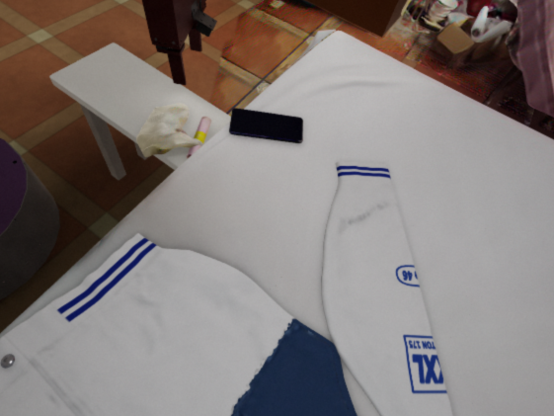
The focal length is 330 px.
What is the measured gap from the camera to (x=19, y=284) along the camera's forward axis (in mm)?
1089

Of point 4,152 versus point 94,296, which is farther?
point 4,152

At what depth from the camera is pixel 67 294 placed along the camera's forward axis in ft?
1.574

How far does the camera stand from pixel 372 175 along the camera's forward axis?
0.686 metres

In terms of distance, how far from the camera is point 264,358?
0.481m

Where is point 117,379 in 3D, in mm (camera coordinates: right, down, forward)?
(-210, 225, 435)

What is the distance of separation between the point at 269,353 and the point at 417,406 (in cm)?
22.3

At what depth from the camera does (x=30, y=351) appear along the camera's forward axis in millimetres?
437

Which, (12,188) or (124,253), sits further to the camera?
(12,188)

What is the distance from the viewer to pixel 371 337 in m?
0.517

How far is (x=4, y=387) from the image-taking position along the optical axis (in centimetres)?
41.3

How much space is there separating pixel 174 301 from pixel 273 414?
206mm

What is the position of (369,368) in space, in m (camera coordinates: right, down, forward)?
(0.137, 0.237, 0.496)

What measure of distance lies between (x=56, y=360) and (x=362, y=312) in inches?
17.28

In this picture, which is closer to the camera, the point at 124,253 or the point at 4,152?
the point at 124,253

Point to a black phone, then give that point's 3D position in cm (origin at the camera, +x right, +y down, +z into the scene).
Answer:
[267,125], at (-2.1, -17.5, 71.3)

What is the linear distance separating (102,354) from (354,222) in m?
0.448

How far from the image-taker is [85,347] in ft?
1.466
